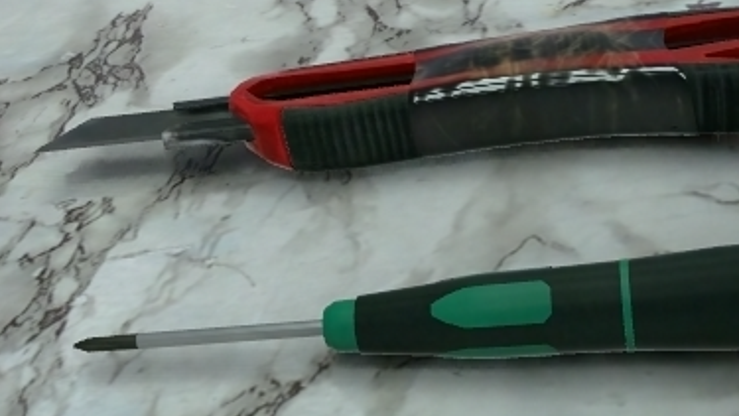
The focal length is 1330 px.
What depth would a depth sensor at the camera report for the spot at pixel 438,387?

~232 millimeters

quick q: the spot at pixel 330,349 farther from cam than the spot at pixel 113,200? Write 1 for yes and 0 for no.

0

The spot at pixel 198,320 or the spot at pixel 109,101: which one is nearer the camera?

the spot at pixel 198,320

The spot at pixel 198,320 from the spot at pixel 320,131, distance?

~58 millimeters

